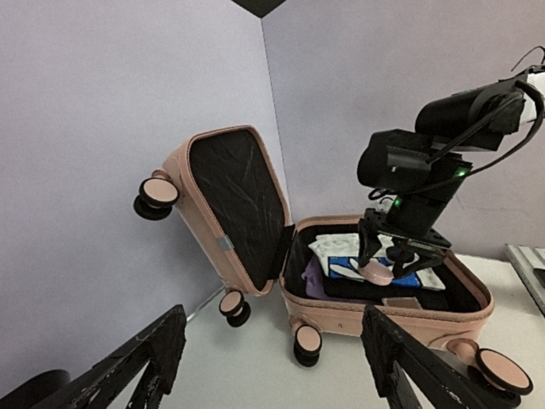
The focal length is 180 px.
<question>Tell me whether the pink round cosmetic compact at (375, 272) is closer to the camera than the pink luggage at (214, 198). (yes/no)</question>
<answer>yes</answer>
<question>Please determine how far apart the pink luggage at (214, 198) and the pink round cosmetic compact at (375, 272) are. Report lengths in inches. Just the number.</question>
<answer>13.3</answer>
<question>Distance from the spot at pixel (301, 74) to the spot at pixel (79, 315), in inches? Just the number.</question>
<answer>38.2</answer>
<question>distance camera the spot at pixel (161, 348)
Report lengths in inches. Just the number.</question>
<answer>2.8</answer>
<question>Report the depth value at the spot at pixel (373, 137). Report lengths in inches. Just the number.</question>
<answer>9.0</answer>
